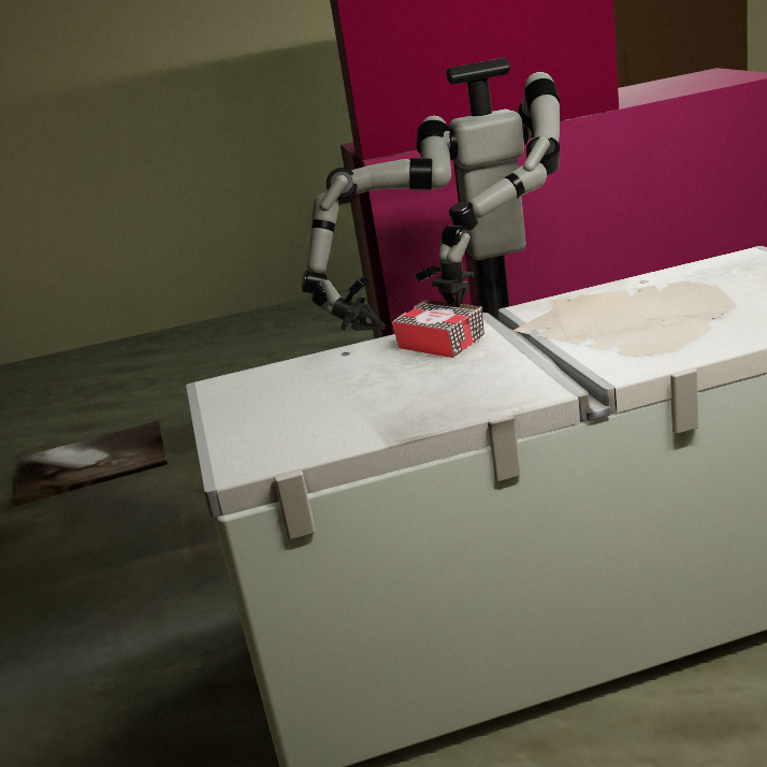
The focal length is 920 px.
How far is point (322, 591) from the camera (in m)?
2.02
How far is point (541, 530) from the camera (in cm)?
210.6
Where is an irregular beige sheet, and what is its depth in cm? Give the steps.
Location: (692, 298)
Opposite edges: (558, 318), (728, 295)
Apparent span = sqrt((728 - 558)^2 + (318 - 295)^2) = 172 px
True span: about 43.8 cm
Distance = focal length * true span / apparent span = 920 * 43.8 / 172 = 234.3 cm
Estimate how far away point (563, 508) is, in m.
2.10
